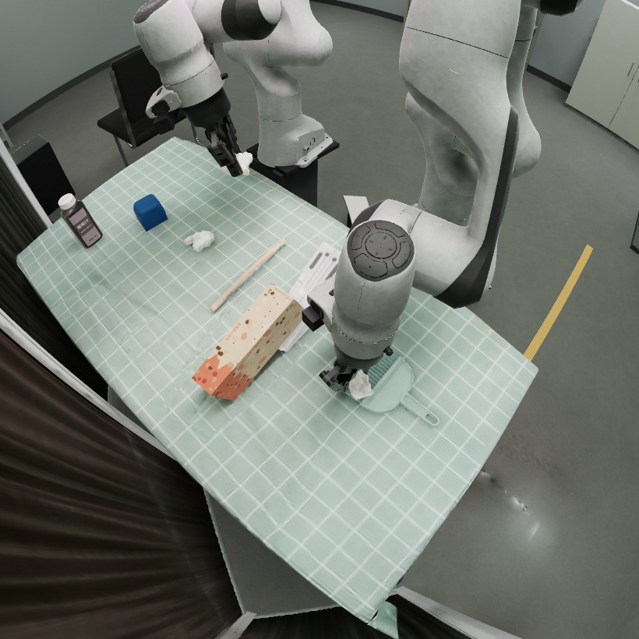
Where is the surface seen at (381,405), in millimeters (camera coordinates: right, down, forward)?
(110, 152, 698)

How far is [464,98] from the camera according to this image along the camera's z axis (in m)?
0.327

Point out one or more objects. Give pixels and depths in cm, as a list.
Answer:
- speckled box (253, 333): 64.5 cm
- wooden stick (251, 272): 84.0 cm
- dark bottle (90, 230): 87.0 cm
- blue block (146, 212): 88.7 cm

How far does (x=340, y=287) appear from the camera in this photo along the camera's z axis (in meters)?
0.432

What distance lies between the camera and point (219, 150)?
0.602 m

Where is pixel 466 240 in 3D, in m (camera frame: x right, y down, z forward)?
(0.168, -0.092, 0.438)

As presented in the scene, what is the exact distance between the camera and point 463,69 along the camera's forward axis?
0.307 metres

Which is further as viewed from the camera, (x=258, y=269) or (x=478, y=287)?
(x=258, y=269)

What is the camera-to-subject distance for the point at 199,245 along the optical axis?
34.44 inches

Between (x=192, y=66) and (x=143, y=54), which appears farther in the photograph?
(x=143, y=54)

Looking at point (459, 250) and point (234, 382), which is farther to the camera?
point (234, 382)

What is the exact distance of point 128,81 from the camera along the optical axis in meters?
1.286

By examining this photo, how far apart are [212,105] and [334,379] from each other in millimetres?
469

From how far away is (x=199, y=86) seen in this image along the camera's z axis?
52.0cm

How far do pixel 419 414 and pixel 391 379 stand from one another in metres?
0.084

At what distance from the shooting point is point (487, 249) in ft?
1.394

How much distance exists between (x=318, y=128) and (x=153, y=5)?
2.174 feet

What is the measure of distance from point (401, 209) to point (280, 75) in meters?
0.630
